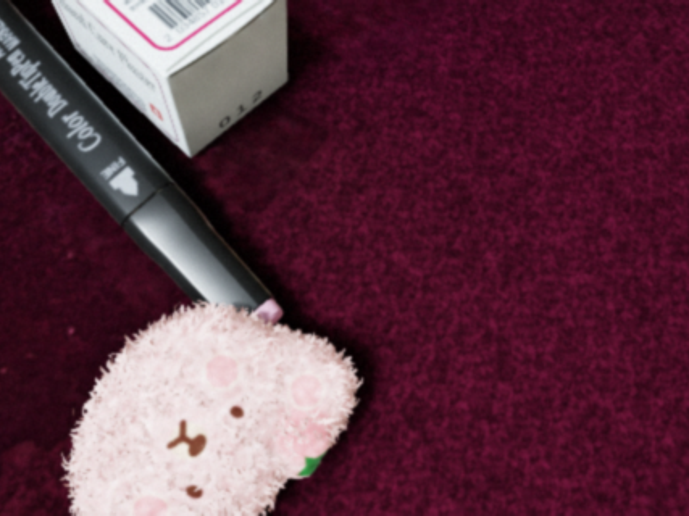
Work out which of the surface at (502, 28) and the pink plush charm at (204, 449) is closer to the camera. the pink plush charm at (204, 449)
What is the Euclidean distance between the surface at (133, 183) and the pink plush charm at (204, 449)? Answer in centimetres. 5.9 cm
whether the surface at (133, 183) is farther from the viewer than the surface at (321, 54)
Reply YES or NO. NO
What's the straight distance from the surface at (20, 36) over to the surface at (455, 250)? Answer in centimetres. 11.2 cm
